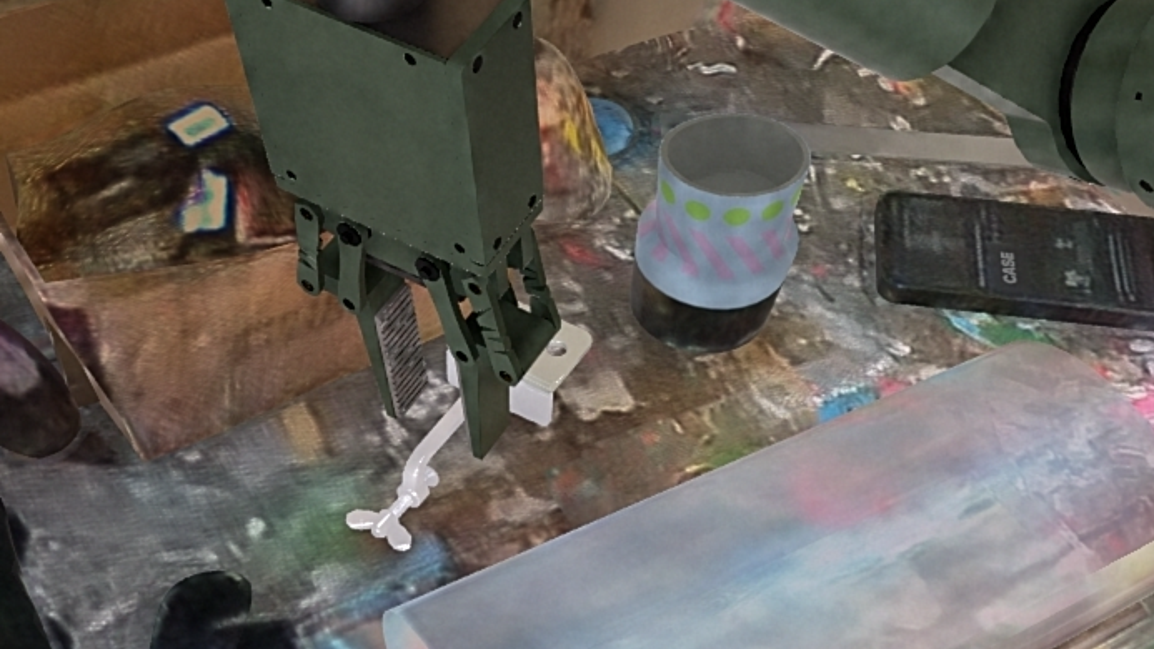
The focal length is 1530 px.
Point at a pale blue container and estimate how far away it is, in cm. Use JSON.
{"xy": [718, 302], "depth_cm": 72.0}
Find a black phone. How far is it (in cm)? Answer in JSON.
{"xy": [1088, 272], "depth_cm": 79.8}
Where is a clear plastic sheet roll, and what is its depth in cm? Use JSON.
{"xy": [776, 551], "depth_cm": 56.6}
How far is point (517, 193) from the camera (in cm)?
52.9
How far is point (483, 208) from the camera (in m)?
0.511
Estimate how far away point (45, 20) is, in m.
0.704
